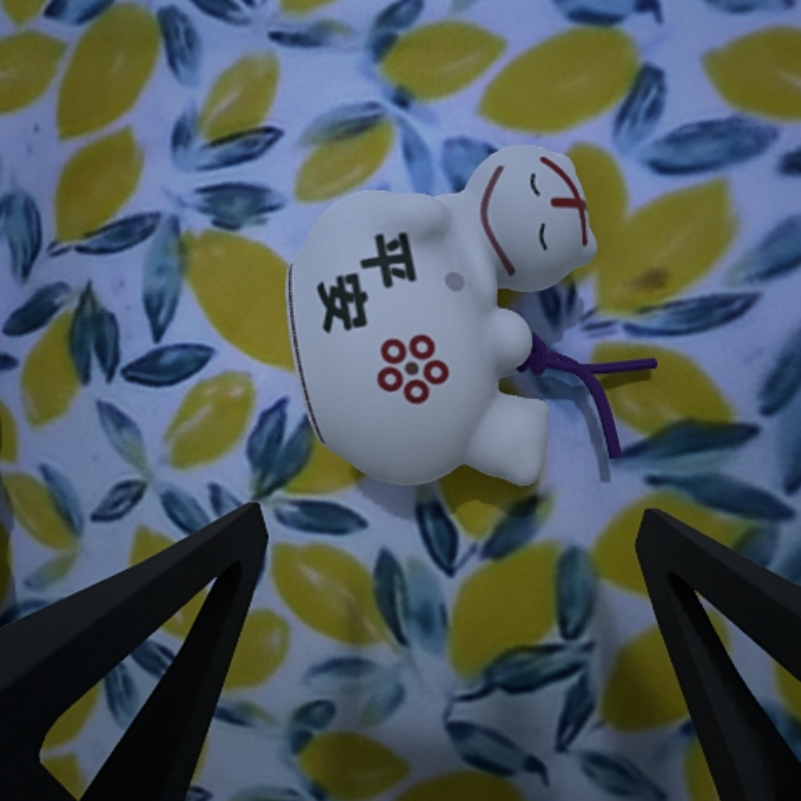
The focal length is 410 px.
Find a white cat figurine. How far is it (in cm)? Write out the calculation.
Position in the image: (397, 334)
Endpoints: (423, 193), (510, 481)
Span in pixels = √((510 - 423)² + (481 - 193)²) = 301 px
True span ≈ 9.9 cm
Depth = focal length · true span / span in pixels = 410 · 9.9 / 301 = 13.5 cm
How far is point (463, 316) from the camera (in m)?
0.133
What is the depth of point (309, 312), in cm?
13.2
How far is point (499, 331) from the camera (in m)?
0.136
